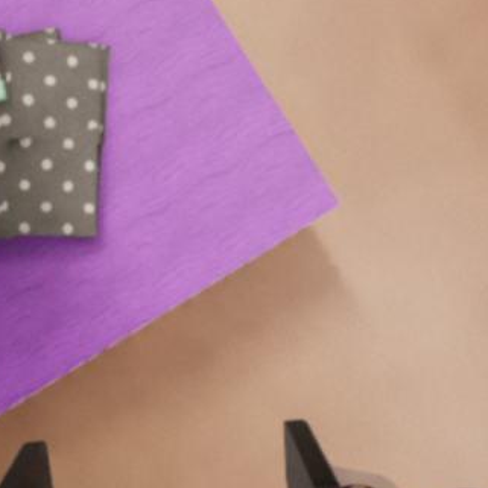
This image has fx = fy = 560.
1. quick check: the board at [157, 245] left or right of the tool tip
left
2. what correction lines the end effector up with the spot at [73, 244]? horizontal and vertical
left by 9.0 centimetres; up by 2.2 centimetres
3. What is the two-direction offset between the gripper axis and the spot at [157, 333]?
left by 2.0 centimetres; down by 8.1 centimetres
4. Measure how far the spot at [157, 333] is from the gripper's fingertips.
42.7 centimetres
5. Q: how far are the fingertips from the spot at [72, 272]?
35.2 centimetres
